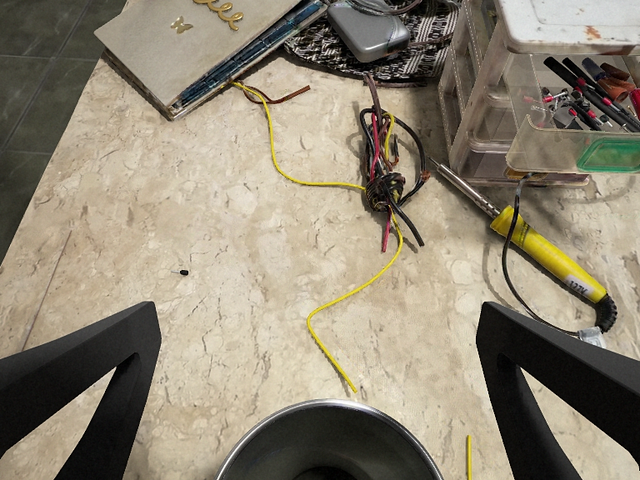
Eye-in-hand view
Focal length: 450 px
Q1. Would you say pixel (561, 352) or the yellow soldering iron located at (532, 239) is farther from the camera?
Options: pixel (561, 352) | the yellow soldering iron located at (532, 239)
A1. the yellow soldering iron located at (532, 239)

Q2. How far is the gray rounded box located at (368, 37) from where the picture was taken?
Options: 0.237 metres | 0.117 metres | 0.479 metres
A2. 0.479 metres

Q3. What distance is pixel (94, 281) from the camera at?
Options: 0.374 metres | 0.212 metres | 0.120 metres | 0.660 metres
A3. 0.374 metres

Q4. Tell me how far into the scene pixel (572, 182) sits, measured from the camera.
Options: 0.279 metres | 0.421 metres | 0.123 metres | 0.185 metres
A4. 0.421 metres

Q5. Tell me how far into the scene pixel (442, 245) sits, measured from the camera.
Options: 0.233 metres | 0.394 metres
A5. 0.394 metres

